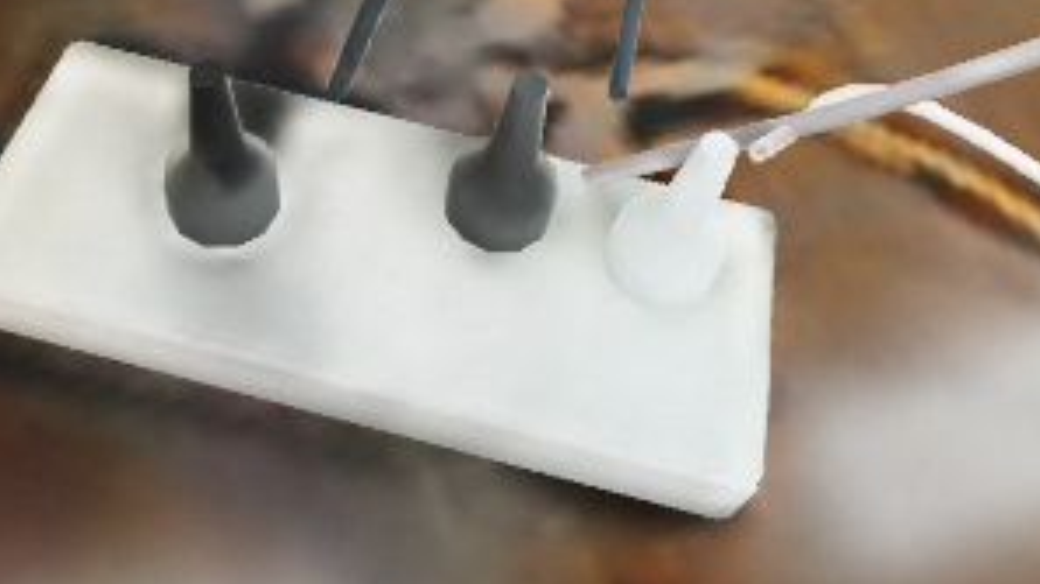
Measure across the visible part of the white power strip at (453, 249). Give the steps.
Actual span ≈ 24.3 cm
Edge pixels: (14, 133), (769, 333)
Apparent span = √((769 - 14)² + (333 - 133)²) = 781 px
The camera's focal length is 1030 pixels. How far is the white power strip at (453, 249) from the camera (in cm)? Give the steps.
Distance from the camera = focal length · actual span / apparent span = 1030 · 24.3 / 781 = 32.0 cm
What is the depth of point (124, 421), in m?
0.311
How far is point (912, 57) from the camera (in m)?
0.432
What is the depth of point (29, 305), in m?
0.298
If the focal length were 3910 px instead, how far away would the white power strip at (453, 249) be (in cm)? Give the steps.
Distance from the camera = focal length · actual span / apparent span = 3910 · 24.3 / 781 = 121.7 cm
